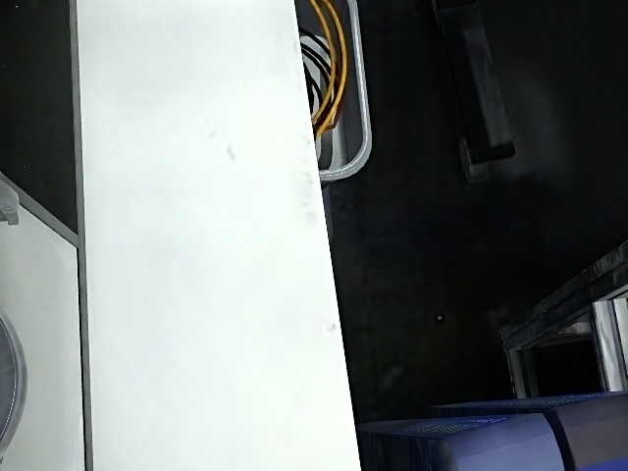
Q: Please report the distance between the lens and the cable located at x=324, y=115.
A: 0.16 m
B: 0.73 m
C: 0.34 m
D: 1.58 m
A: D
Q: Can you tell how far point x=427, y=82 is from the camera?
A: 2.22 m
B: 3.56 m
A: A
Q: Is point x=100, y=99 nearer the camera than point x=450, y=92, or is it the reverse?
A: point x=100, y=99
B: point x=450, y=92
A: A
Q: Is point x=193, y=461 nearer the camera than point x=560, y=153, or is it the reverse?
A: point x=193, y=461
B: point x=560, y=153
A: A
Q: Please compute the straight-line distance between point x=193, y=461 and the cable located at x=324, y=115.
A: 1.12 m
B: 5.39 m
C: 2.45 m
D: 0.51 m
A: D
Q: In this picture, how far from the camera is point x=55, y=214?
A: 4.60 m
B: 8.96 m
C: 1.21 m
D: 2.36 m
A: C
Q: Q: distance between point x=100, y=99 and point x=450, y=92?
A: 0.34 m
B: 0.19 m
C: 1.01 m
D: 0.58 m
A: C
